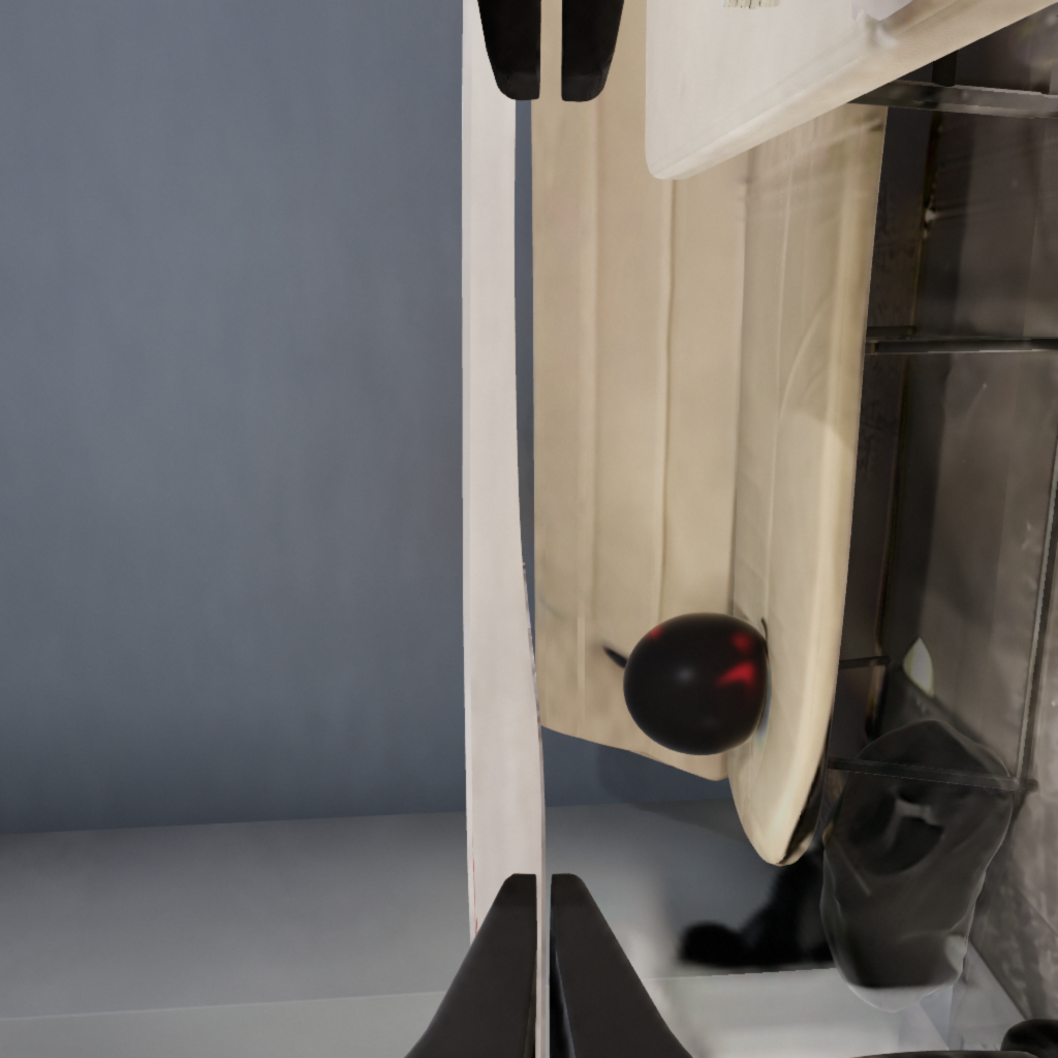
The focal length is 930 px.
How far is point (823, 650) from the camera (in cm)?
146.4
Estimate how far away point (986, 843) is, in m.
1.630
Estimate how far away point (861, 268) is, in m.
1.295
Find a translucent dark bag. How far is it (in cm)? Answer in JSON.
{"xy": [882, 926], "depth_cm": 168.3}
